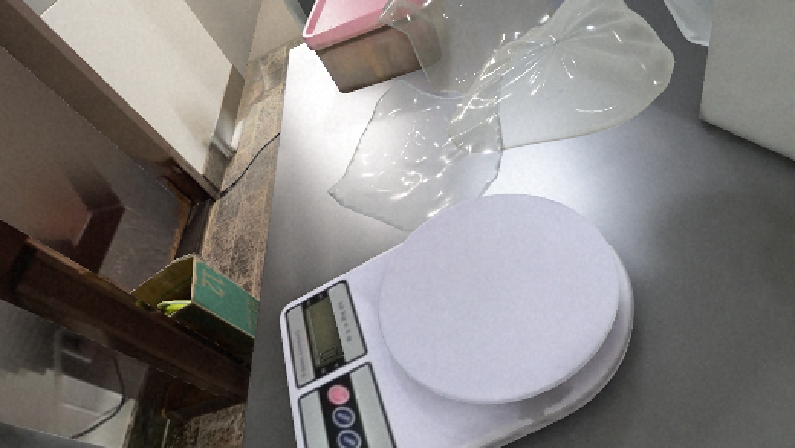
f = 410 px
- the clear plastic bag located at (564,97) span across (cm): 14.0
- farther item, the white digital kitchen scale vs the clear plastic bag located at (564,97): clear plastic bag
